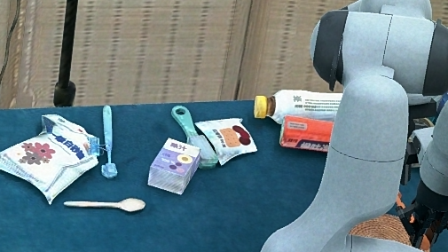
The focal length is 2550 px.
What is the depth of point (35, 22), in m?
5.018
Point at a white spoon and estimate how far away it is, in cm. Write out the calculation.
Location: (124, 205)
Endpoints: (64, 204), (145, 204)
Apparent size = 145 - 64 = 81 px
Physical size ≈ 13.9 cm
Depth = focal length * physical size / apparent size = 2550 * 13.9 / 81 = 437.6 cm
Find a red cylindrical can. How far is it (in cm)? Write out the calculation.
Location: (300, 136)
Endpoints: (303, 148), (308, 119)
Apparent size = sqrt((308 - 303)^2 + (148 - 119)^2) = 29 px
Physical size ≈ 5.3 cm
Depth = focal length * physical size / apparent size = 2550 * 5.3 / 29 = 466.0 cm
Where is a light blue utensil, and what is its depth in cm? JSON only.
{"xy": [111, 169], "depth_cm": 438.1}
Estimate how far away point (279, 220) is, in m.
4.343
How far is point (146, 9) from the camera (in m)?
5.071
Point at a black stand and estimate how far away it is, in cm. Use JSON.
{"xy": [66, 97], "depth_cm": 496.1}
